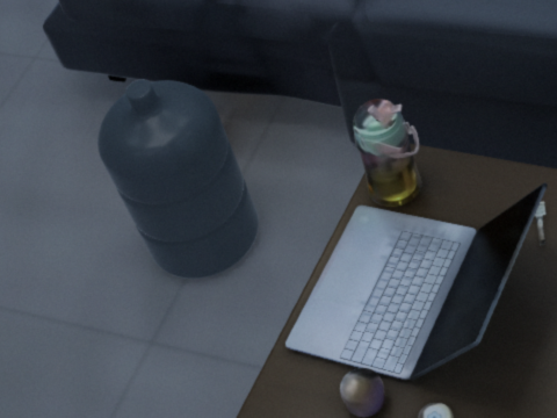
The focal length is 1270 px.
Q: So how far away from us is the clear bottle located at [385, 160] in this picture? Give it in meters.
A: 2.25
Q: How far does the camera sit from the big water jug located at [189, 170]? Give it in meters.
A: 2.67
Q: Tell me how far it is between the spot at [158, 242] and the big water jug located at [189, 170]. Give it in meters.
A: 0.25
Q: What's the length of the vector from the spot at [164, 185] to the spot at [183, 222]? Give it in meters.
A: 0.13
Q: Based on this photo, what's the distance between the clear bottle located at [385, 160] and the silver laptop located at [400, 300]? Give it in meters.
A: 0.25
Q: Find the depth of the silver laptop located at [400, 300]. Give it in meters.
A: 2.18
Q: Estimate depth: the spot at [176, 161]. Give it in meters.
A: 2.64
